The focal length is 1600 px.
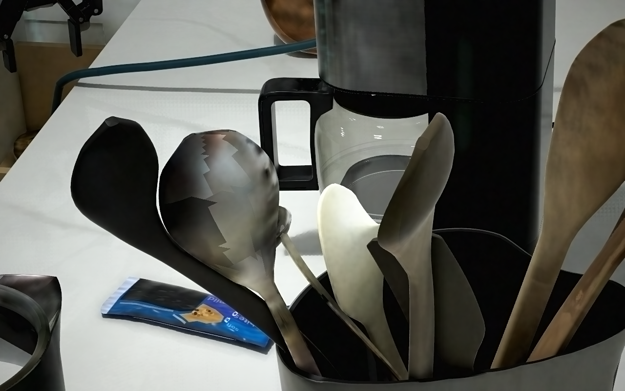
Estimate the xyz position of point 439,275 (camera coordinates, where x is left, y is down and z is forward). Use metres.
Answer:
(-0.071, 0.045, 0.888)

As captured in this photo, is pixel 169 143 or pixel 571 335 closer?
pixel 571 335

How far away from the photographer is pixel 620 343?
3.132ft

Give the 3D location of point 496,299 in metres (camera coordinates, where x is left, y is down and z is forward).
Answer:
(-0.116, 0.066, 1.010)

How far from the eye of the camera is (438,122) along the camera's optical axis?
78.7 cm

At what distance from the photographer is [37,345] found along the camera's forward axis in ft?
2.597

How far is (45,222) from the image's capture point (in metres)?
1.352

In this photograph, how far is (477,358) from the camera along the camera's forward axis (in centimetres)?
103.1

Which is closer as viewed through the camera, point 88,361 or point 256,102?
point 88,361

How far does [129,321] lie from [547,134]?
13.72 inches

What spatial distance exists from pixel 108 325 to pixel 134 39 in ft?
1.762

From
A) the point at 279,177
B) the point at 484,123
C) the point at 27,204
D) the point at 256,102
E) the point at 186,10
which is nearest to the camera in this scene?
the point at 484,123

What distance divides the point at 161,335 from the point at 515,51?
33.8 cm

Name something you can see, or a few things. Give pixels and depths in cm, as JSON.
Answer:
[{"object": "black spoon", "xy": [129, 181], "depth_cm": 80.6}, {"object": "large steel spoon", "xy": [198, 202], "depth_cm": 83.3}, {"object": "dark teal cable", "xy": [248, 55], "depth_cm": 151.5}, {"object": "wooden spoon", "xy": [601, 63], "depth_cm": 93.3}, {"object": "brown wooden utensil", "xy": [598, 275], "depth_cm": 93.8}, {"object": "blue black packet", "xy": [172, 299], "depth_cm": 121.5}]

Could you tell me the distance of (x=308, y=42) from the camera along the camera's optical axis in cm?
149.6

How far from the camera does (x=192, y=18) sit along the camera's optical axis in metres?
1.719

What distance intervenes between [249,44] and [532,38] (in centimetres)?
58.3

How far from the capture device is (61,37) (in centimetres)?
204.1
